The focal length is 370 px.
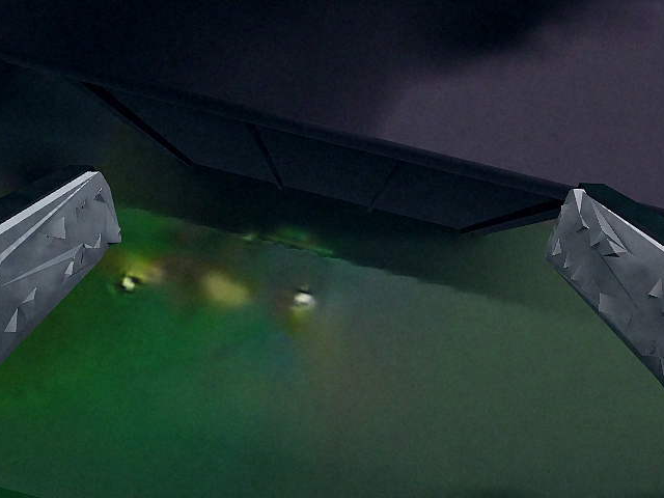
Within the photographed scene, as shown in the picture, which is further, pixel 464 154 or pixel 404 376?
pixel 404 376

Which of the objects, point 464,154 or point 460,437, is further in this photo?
point 460,437

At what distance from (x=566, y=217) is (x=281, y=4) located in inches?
12.97

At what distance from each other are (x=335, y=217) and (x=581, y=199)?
1.908ft

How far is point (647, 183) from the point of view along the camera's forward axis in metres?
0.31

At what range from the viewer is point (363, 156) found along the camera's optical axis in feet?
1.28

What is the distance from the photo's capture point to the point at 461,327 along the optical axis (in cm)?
63.7

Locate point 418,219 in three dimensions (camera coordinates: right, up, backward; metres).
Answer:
(0.150, 0.051, -0.647)

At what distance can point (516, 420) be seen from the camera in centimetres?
63.0

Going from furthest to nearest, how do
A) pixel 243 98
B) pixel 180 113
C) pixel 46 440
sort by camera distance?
pixel 46 440 → pixel 180 113 → pixel 243 98

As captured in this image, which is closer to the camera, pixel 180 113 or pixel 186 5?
pixel 186 5

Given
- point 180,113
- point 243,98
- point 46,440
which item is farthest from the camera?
point 46,440

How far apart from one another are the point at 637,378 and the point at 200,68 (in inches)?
31.42

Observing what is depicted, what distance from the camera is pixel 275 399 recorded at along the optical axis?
0.62 m

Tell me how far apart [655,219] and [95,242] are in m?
0.09

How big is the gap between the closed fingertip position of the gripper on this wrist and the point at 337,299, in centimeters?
57.2

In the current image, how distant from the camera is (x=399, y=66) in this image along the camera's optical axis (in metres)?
0.31

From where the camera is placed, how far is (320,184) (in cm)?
56.8

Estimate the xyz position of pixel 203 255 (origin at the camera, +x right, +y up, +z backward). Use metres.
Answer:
(-0.221, -0.012, -0.636)

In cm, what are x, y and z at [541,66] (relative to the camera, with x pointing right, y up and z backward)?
(17.5, 15.3, -31.6)

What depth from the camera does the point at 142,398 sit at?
620mm

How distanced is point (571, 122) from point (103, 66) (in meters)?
0.39

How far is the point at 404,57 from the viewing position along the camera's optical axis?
0.31m

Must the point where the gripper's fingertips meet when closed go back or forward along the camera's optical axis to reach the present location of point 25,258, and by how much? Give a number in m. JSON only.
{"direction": "back", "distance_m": 0.021}

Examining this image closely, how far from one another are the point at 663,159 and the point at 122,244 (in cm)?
71.5

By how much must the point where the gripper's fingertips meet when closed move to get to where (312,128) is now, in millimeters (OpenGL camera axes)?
(-16, 95, -241)

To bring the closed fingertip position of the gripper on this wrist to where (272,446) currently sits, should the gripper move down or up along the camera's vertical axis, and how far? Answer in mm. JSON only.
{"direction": "down", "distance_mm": 337}
